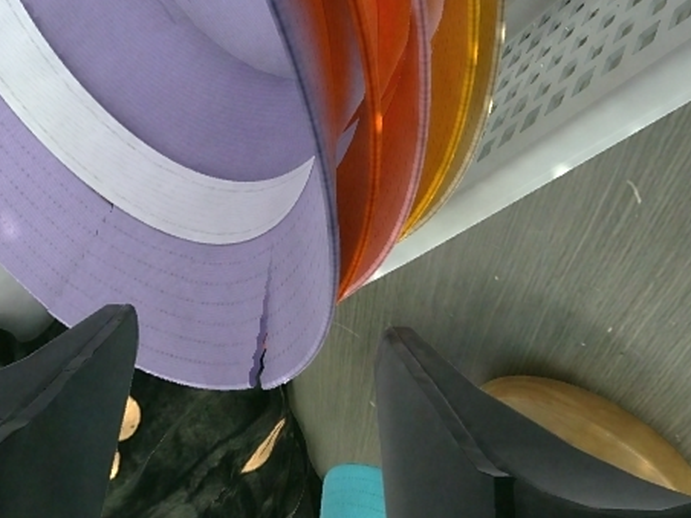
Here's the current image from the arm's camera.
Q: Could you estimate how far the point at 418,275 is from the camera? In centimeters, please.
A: 45.4
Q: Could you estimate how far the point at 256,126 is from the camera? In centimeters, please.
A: 28.2
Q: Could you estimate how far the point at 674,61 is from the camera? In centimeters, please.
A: 17.5
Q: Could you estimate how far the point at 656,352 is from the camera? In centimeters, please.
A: 37.8
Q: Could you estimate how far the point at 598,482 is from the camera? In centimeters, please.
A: 7.7
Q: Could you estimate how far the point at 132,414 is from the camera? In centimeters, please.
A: 53.4
